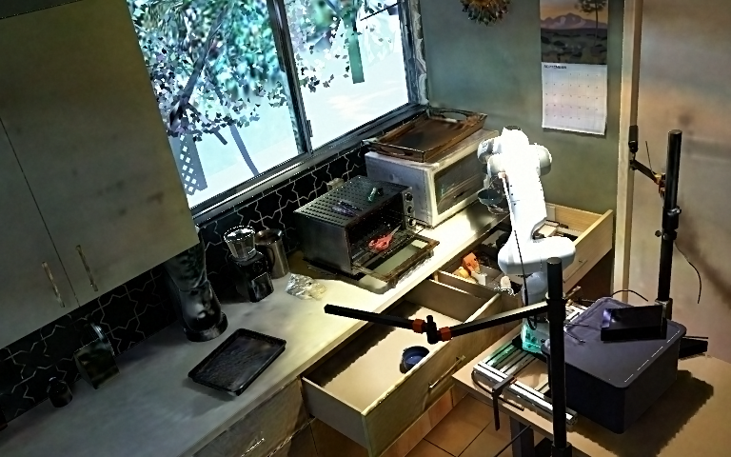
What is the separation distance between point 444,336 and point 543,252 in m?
0.633

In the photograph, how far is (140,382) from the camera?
227.3cm

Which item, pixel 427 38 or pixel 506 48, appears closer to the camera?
pixel 506 48

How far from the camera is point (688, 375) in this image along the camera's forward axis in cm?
211.6

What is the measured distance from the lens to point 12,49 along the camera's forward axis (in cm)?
164.6

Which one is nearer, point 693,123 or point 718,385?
point 718,385

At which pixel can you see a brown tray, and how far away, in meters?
(423, 143), 3.051 meters

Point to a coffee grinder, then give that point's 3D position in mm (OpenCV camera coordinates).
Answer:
(246,268), at (-469, 155, 2543)

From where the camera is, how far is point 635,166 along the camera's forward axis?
2.475 m

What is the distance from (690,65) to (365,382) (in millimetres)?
1757

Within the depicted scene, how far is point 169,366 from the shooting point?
7.646 ft

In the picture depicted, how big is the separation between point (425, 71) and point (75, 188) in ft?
6.668

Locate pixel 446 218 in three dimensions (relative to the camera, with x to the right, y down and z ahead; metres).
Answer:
(0.374, -0.046, 2.976)

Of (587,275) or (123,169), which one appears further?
(587,275)

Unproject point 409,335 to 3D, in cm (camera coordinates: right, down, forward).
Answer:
(18.2, 43.9, 265.5)

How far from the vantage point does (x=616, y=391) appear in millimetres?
1877

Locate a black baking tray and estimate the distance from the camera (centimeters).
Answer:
[243, 363], 227.9 centimeters

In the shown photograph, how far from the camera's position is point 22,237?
1.766 metres

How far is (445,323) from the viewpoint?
269.3 centimetres

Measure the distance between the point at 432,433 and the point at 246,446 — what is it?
4.048ft
